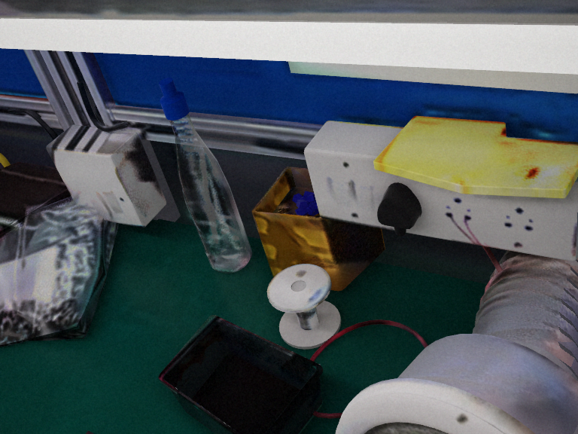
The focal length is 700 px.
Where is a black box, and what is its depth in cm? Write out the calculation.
Pixel: (235, 395)
Opposite edges: (175, 355), (311, 419)
Size in pixels = √((311 − 175)² + (419 − 355)²) = 150 px
True size ≈ 14.9 cm
Distance = focal length × true size ÷ size in pixels = 700 × 14.9 ÷ 150 = 69.5 cm
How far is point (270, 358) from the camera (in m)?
0.698
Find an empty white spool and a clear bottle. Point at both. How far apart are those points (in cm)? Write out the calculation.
Empty white spool: at (308, 297), depth ≈ 70.9 cm
Clear bottle: at (199, 181), depth ≈ 77.1 cm
Offset across the image ≈ 17.1 cm
Depth offset = 77.1 − 70.9 = 6.2 cm
Straight-line distance = √(offset across the image² + depth offset²) = √(17.1² + 6.2²) = 18.2 cm
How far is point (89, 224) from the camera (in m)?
0.933
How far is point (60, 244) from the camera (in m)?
0.915
